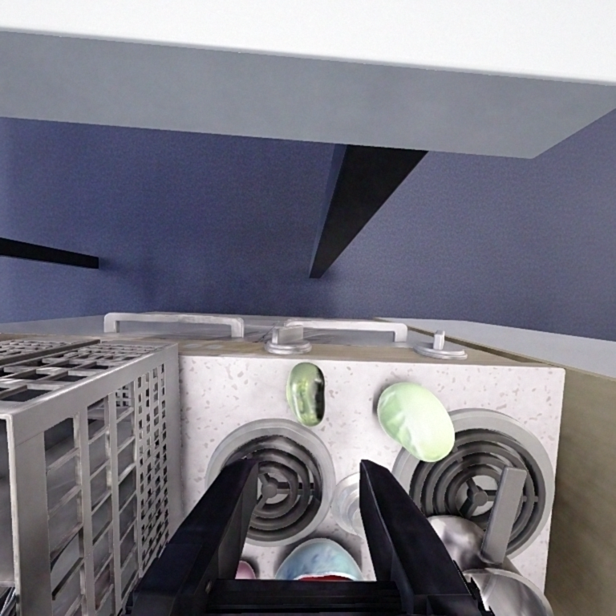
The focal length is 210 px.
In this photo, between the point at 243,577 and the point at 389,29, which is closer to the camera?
the point at 389,29

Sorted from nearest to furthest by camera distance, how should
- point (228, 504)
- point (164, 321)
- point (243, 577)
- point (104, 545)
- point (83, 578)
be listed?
point (228, 504) → point (83, 578) → point (104, 545) → point (243, 577) → point (164, 321)

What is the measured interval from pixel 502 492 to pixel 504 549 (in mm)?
43

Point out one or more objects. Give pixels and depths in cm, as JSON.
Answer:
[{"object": "green toy vegetable", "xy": [305, 382], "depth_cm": 16.5}, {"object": "oven knob", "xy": [455, 351], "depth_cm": 24.3}, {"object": "green toy cabbage", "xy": [427, 439], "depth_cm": 14.6}, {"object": "light blue bowl", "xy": [319, 561], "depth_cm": 17.5}]

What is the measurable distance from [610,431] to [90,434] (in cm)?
42.0

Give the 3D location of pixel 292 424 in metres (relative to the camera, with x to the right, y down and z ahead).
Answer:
(-0.015, 0.109, 0.194)

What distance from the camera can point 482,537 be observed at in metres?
0.173

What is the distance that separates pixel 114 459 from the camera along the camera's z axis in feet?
0.391

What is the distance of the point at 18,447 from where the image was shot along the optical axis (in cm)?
7.6

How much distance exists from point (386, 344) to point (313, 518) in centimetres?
21.7

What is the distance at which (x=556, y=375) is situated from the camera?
0.669 ft

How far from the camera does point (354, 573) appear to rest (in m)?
0.172

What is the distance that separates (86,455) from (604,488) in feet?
1.224

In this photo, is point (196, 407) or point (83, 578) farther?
point (196, 407)

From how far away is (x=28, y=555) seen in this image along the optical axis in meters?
0.079

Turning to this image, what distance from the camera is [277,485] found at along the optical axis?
19.1 cm

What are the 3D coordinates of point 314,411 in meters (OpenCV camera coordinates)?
(0.005, 0.078, 0.158)

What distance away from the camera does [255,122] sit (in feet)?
0.208
